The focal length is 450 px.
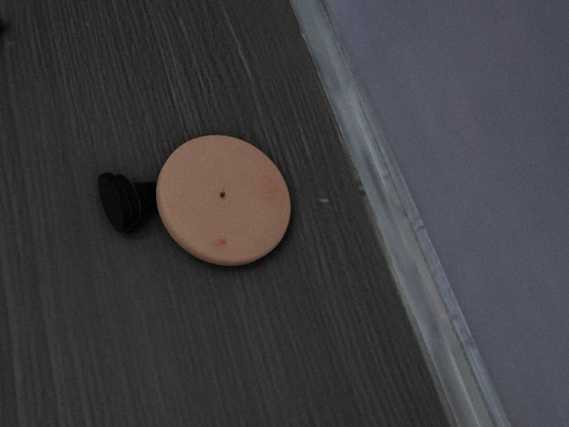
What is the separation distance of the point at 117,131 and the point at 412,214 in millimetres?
159

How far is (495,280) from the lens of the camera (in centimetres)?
20.8

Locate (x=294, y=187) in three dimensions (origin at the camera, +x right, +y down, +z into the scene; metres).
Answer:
(0.005, -0.012, 0.208)

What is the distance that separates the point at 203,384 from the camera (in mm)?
164

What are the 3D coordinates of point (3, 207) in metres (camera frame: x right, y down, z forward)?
(-0.108, -0.002, 0.172)

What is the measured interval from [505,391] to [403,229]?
94 mm

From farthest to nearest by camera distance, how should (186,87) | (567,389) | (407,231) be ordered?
(407,231), (186,87), (567,389)

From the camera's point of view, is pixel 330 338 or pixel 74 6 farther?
pixel 74 6

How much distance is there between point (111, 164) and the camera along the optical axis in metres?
0.190

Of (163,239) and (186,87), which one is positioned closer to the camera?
(163,239)

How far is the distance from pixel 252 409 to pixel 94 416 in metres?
0.054

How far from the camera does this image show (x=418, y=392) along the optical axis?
18.2cm

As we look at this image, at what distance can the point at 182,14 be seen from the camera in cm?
23.4

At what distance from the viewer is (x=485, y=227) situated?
20.7cm

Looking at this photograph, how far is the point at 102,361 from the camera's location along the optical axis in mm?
159

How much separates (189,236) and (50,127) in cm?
8.2

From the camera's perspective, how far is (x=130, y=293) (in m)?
0.170
